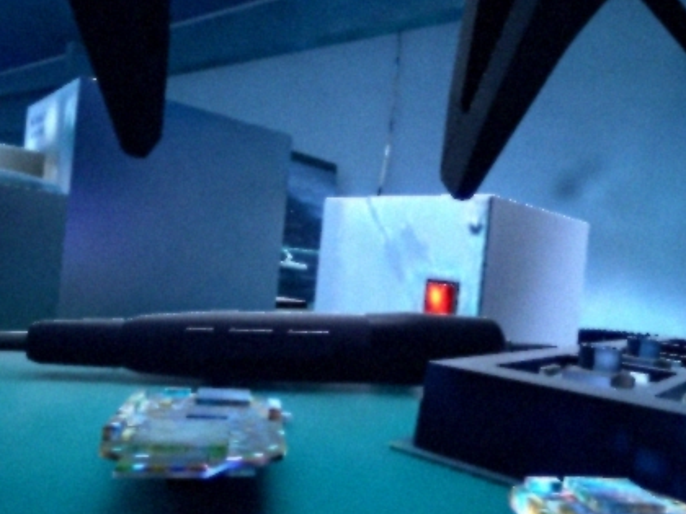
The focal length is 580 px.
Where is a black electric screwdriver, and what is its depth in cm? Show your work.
Pixel: (146, 338)
Opposite edges: (222, 311), (222, 379)
Span in the image = 379 - 311 = 68 px
Real span: about 3.0 cm
Distance = focal length * real span / span in the image = 580 * 3.0 / 68 = 25.6 cm
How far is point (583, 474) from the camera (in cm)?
15.5
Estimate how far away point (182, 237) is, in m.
0.35
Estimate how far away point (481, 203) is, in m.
0.34
